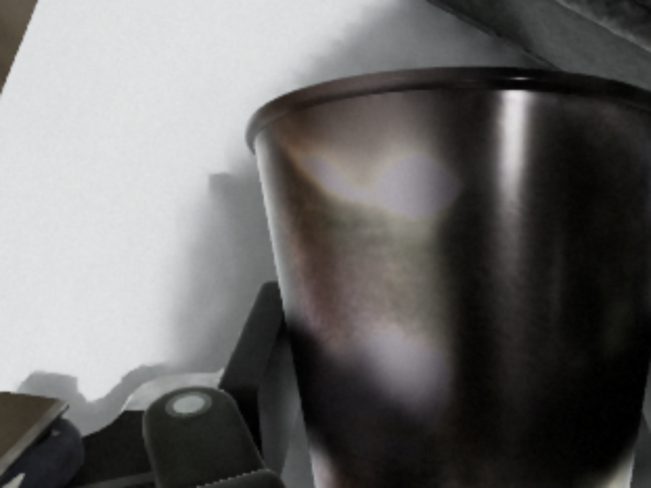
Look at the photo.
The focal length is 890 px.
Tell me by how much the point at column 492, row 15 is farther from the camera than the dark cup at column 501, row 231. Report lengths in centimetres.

7.6

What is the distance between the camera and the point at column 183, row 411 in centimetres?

11.4

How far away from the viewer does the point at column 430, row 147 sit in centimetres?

11.4

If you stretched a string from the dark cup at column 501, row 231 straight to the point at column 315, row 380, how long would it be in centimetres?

3.6

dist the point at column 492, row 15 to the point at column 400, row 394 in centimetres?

10.3

